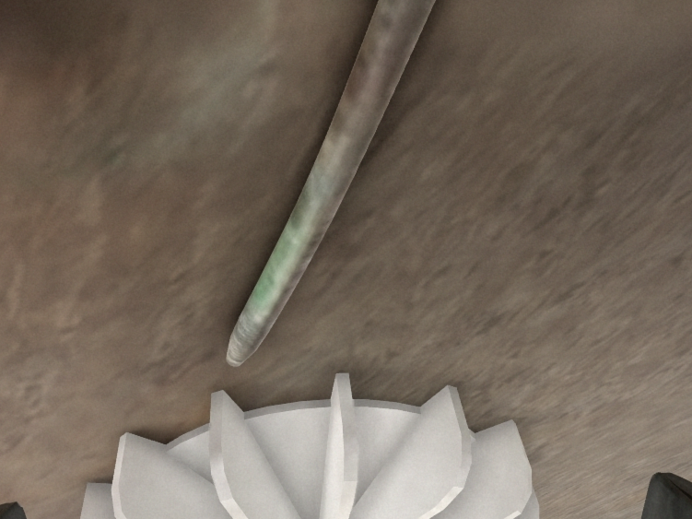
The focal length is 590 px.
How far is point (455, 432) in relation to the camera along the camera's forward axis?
111mm

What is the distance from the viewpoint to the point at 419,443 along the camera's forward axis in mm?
119

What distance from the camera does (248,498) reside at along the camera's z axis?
10.6 cm

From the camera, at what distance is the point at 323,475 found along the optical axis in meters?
0.123

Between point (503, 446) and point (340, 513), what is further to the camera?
point (503, 446)

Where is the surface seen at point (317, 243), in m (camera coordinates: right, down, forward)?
(-0.004, -0.002, 0.079)

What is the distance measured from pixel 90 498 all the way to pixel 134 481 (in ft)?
0.077

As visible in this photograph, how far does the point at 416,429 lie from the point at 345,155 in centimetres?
7.1

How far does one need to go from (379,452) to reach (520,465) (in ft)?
0.098

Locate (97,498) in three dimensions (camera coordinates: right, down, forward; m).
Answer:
(-0.054, 0.052, 0.127)

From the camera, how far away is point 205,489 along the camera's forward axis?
122 mm

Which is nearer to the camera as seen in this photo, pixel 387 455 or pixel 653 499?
pixel 653 499

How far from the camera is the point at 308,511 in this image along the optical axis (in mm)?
128

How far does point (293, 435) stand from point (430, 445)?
0.089 ft

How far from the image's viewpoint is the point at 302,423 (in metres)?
0.116

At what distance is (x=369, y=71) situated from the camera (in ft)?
0.205
